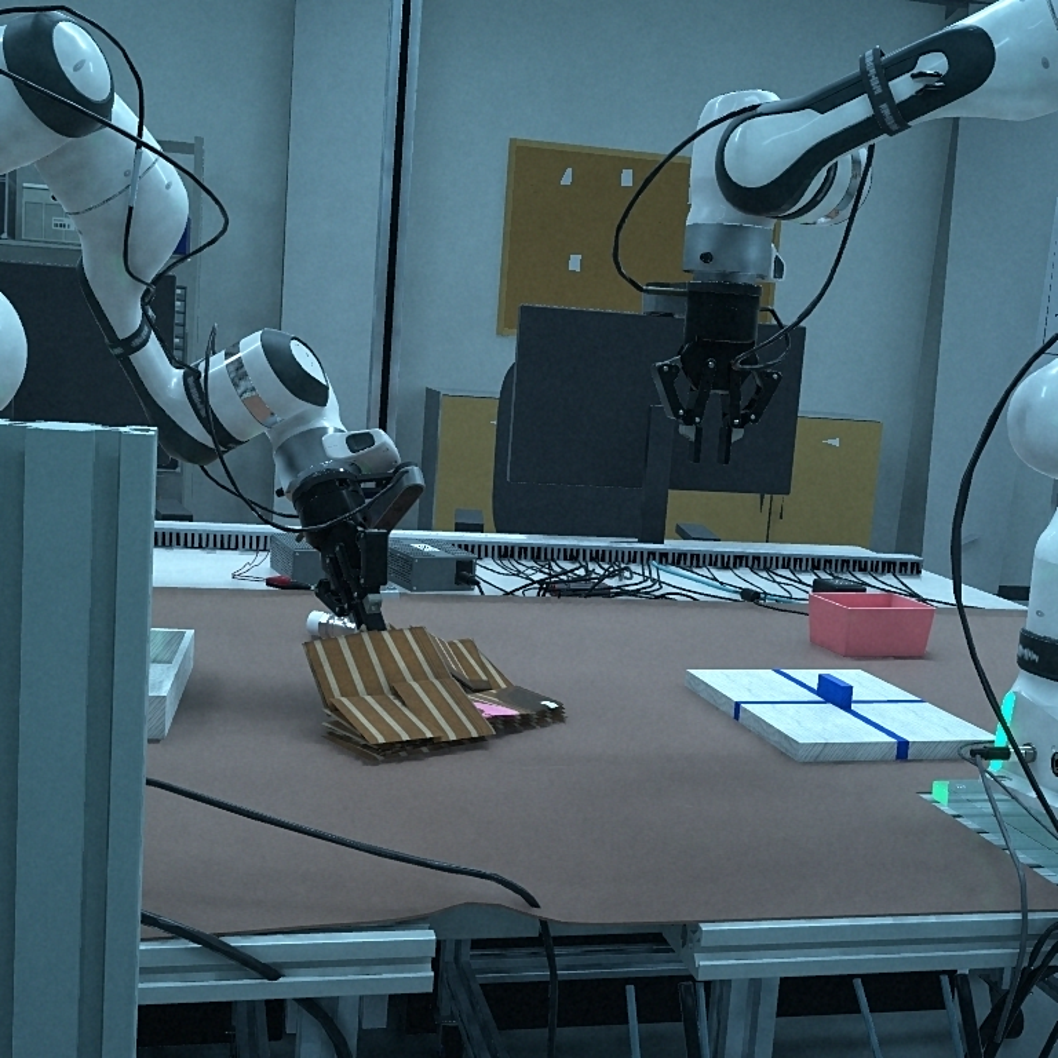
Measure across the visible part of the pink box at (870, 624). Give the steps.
Actual size ≈ 17.0 cm
Edges: (808, 624), (932, 624)
Apparent size = 932 - 808 = 124 px
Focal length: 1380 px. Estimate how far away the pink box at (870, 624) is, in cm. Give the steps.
Depth = focal length × actual size / apparent size = 1380 × 17.0 / 124 = 189.2 cm
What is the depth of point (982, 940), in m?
1.051
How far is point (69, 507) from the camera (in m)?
0.608
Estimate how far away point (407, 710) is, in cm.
135.8
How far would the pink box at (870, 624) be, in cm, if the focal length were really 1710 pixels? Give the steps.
Depth = focal length × actual size / apparent size = 1710 × 17.0 / 124 = 234.4 cm
